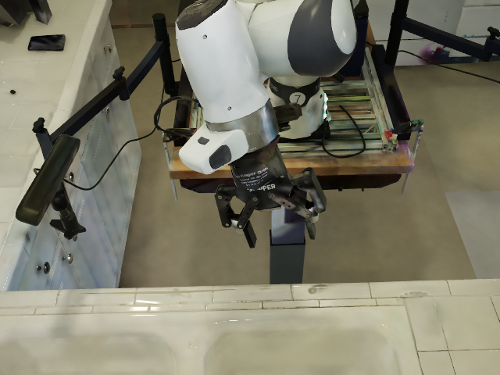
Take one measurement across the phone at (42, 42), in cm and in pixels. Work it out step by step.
Physical size ≈ 11.9 cm
Endpoints: (29, 42), (64, 42)
Size in pixels = 64 − 29 = 35 px
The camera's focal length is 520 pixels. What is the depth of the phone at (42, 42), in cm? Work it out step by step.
Depth = focal length × physical size ÷ size in pixels = 520 × 11.9 ÷ 35 = 176.8 cm
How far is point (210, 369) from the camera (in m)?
1.033
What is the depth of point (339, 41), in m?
0.595
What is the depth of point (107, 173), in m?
1.907
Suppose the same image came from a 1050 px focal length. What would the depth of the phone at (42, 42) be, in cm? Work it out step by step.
Depth = focal length × physical size ÷ size in pixels = 1050 × 11.9 ÷ 35 = 357.0 cm
